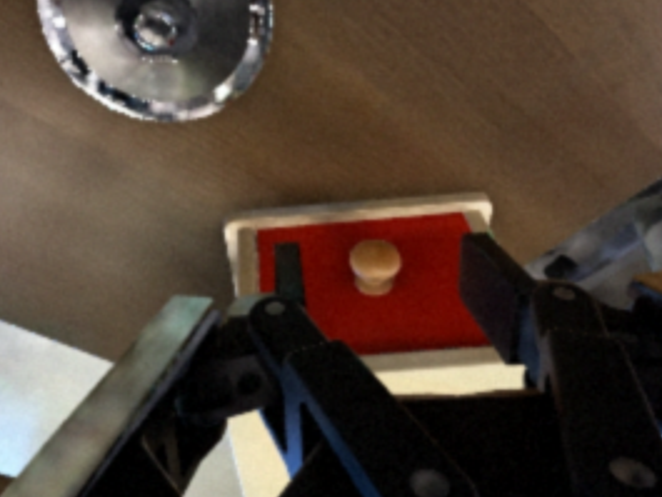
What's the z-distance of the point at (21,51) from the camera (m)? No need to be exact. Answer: 0.23
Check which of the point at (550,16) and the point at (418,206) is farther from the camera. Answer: point at (418,206)
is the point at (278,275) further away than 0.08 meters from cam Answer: Yes
